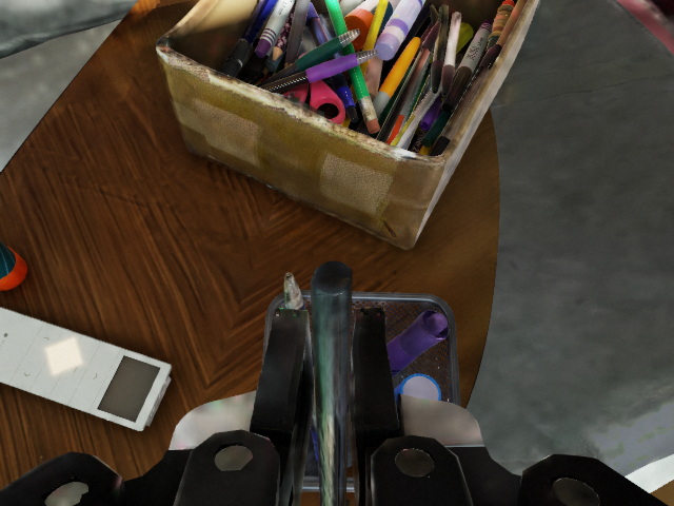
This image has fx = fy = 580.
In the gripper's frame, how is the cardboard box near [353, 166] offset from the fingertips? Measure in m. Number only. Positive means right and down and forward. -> [0.011, 0.034, 0.261]
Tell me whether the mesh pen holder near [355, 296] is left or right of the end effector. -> right
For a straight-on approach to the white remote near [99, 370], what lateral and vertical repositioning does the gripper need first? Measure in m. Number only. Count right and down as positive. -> [-0.150, 0.152]
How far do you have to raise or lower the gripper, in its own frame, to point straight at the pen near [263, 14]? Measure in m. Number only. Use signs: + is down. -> -0.052
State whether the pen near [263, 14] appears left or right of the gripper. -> left
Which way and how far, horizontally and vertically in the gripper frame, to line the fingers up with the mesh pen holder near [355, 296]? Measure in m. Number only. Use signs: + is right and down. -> [0.011, 0.078]
